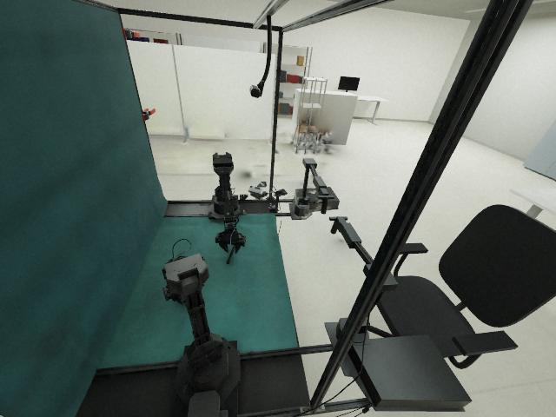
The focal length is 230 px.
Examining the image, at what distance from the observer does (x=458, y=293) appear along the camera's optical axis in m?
1.35

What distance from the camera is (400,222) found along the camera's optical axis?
0.30m

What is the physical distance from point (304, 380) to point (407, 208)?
78.5 centimetres

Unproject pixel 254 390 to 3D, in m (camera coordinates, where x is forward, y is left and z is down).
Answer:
(0.762, 0.075, 0.597)

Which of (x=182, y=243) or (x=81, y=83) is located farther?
(x=182, y=243)

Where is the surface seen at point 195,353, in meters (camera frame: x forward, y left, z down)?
(0.655, 0.234, 0.407)

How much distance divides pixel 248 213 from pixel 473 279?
1360mm

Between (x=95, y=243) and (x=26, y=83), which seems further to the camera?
(x=95, y=243)

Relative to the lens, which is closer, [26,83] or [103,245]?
[26,83]

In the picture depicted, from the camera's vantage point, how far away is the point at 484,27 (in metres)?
0.19

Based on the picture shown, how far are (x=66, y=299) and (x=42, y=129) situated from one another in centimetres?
48.1

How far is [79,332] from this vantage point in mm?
726

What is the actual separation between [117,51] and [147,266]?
0.97m

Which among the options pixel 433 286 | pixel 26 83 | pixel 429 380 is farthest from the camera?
pixel 433 286

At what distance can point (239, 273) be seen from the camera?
114.9 cm

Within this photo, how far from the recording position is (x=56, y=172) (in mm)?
659

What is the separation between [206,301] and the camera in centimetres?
101.1

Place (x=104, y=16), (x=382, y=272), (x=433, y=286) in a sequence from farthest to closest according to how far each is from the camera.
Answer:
(x=433, y=286)
(x=104, y=16)
(x=382, y=272)

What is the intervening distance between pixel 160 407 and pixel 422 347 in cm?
89.2

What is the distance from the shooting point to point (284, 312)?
3.272 ft

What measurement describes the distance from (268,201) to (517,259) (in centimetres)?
137.9

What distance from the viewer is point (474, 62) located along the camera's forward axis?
0.20 m

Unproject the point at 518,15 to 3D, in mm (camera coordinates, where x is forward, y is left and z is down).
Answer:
(180, -186, -150)
